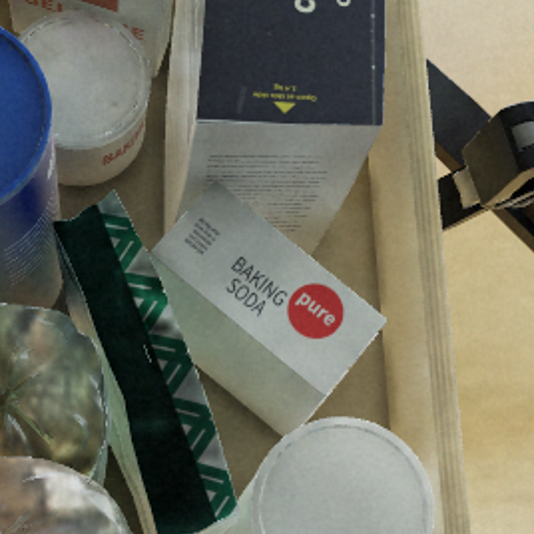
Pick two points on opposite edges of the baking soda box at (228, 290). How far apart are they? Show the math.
True size ≈ 8.8 cm
Edges: (164, 237), (340, 382)
Size in pixels = √((340 − 164)² + (382 − 237)²) = 228 px
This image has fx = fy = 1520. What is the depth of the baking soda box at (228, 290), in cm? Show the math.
Depth = focal length × true size / size in pixels = 1520 × 8.8 / 228 = 58.7 cm
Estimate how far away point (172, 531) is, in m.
0.55
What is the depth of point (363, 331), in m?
0.59
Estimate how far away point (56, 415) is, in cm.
54.7
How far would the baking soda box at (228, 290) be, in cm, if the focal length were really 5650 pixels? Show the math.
Depth = focal length × true size / size in pixels = 5650 × 8.8 / 228 = 218.1 cm
